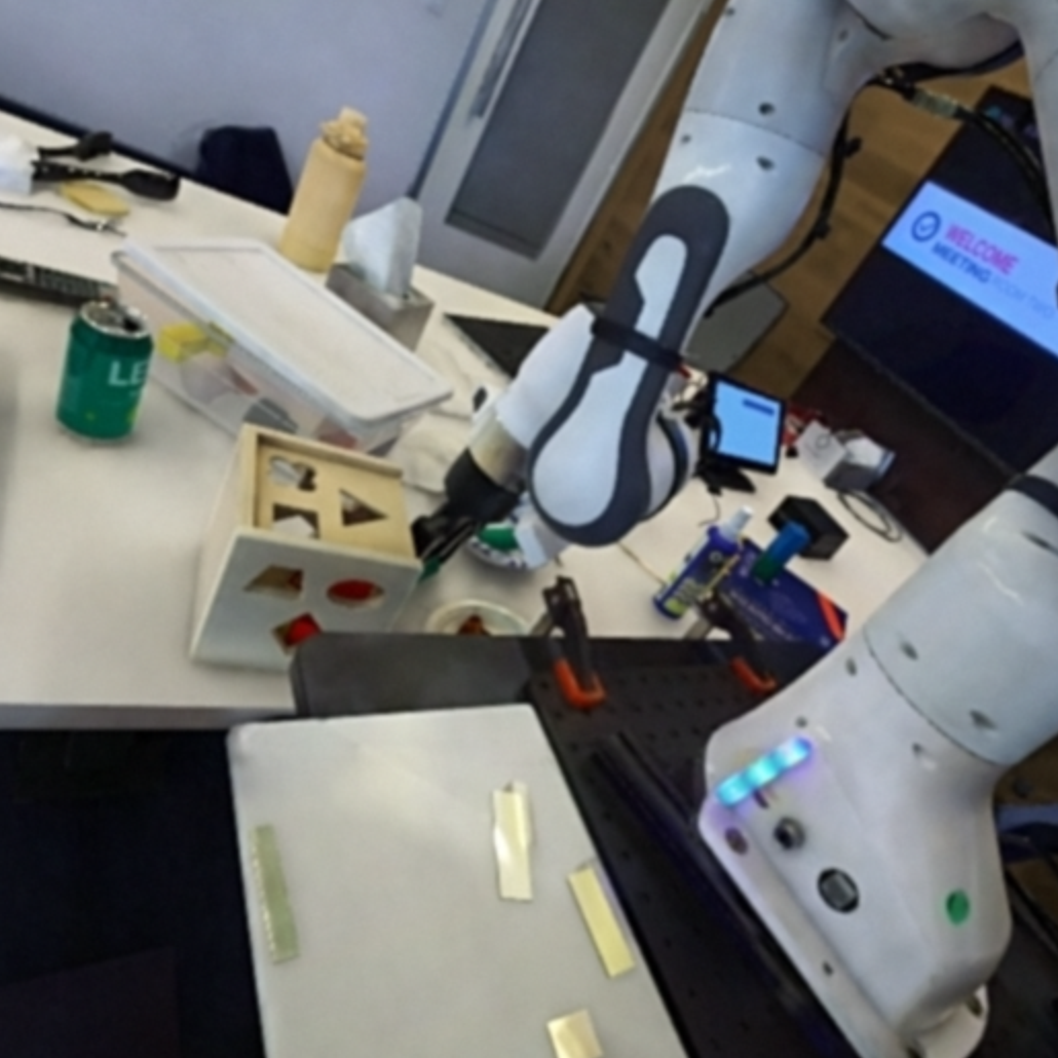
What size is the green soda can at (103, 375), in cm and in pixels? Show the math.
Actual size ~ 12.9 cm
Edge pixels: (91, 439), (118, 304)
Apparent size = sqrt((118 - 91)**2 + (439 - 304)**2) = 138 px
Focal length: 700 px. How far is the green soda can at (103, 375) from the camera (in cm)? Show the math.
Distance from the camera = focal length * actual size / apparent size = 700 * 12.9 / 138 = 65.4 cm
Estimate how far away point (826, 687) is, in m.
0.43
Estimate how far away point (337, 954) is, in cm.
31.1
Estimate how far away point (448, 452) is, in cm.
96.4
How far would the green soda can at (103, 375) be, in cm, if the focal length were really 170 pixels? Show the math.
Distance from the camera = focal length * actual size / apparent size = 170 * 12.9 / 138 = 15.9 cm
